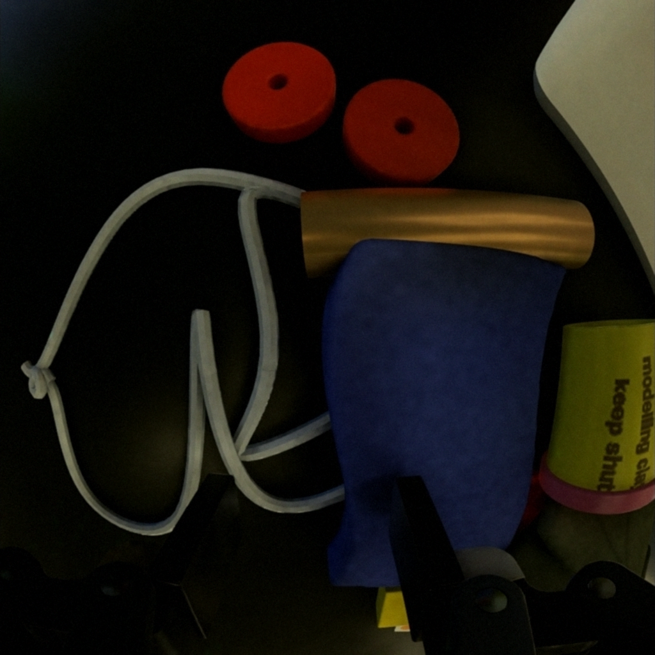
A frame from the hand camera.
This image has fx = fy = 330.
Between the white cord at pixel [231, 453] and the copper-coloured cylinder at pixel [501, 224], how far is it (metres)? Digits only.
0.101
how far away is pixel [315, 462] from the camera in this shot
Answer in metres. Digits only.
0.108
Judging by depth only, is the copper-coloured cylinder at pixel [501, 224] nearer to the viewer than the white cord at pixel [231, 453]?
Yes
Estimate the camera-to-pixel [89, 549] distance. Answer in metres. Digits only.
0.120
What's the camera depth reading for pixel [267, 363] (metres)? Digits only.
0.092
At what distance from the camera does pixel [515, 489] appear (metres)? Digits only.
0.087
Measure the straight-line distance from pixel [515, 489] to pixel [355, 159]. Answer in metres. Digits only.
0.113
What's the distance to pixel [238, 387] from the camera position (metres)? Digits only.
0.104
